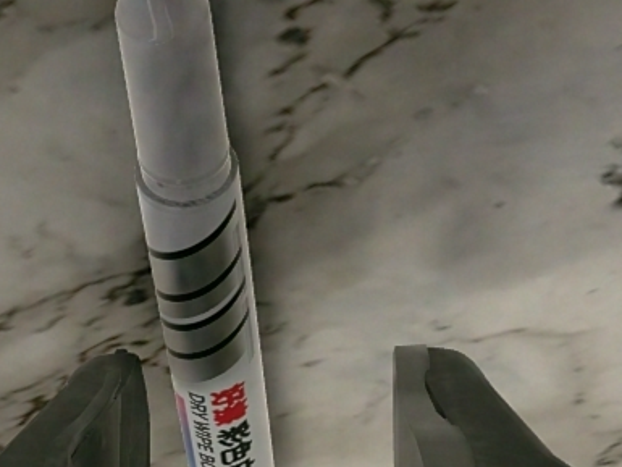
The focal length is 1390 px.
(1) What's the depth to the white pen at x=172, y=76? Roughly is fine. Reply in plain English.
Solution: Approximately 12 cm.
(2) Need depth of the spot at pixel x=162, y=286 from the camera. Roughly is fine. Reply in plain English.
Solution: Close to 14 cm.
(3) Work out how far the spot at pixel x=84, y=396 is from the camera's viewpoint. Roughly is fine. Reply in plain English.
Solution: Approximately 13 cm.
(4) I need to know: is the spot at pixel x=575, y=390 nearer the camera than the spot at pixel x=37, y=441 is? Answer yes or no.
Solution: No
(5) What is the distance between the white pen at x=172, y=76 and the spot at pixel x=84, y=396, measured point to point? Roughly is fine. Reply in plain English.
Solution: That's roughly 3 cm.
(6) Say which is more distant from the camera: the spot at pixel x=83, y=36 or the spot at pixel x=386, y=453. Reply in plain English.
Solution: The spot at pixel x=386, y=453 is further away.
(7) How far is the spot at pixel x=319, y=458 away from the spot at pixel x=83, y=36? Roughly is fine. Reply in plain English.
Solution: Just about 9 cm.
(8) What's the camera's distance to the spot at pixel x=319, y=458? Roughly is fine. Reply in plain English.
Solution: I'd estimate 19 cm.
